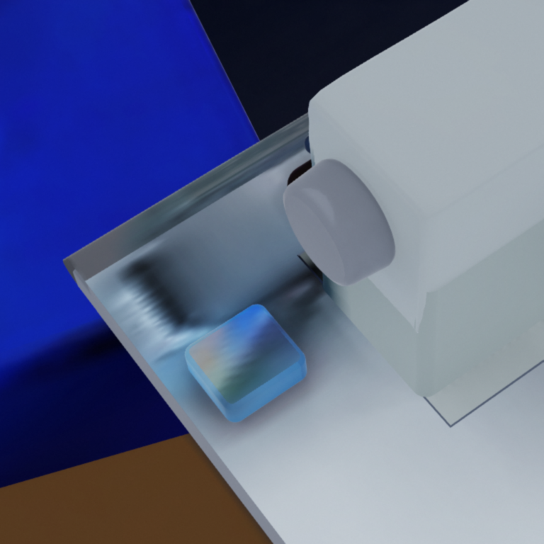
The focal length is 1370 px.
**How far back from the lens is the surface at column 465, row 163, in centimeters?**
Around 78.1 cm.

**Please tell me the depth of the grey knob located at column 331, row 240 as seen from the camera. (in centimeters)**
Around 80.9 cm.

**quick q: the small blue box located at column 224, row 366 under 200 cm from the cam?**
Yep.

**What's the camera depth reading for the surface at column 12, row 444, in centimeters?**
Around 137.6 cm.

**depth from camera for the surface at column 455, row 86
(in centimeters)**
Around 81.2 cm.

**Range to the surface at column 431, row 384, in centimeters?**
Around 94.0 cm.

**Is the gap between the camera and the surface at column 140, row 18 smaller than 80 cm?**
Nope.

